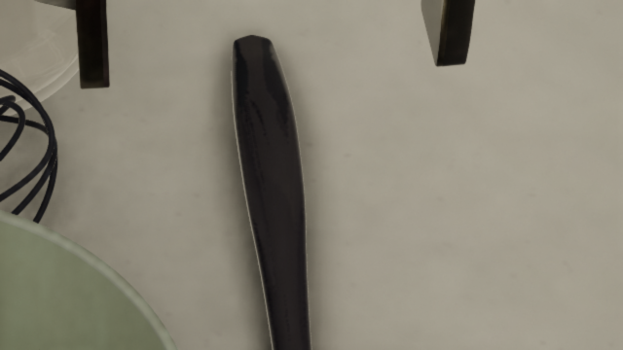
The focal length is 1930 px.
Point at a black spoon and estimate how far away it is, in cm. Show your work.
Position in the image: (265, 145)
Opposite edges: (245, 197), (304, 188)
Apparent size = sqrt((304 - 245)^2 + (197 - 188)^2) = 60 px
Actual size: about 1.7 cm
Distance = focal length * actual size / apparent size = 1930 * 1.7 / 60 = 54.7 cm
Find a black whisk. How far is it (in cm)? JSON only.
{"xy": [13, 87], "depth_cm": 53.9}
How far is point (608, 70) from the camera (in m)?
0.602
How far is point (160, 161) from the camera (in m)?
0.569
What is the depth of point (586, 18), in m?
0.617
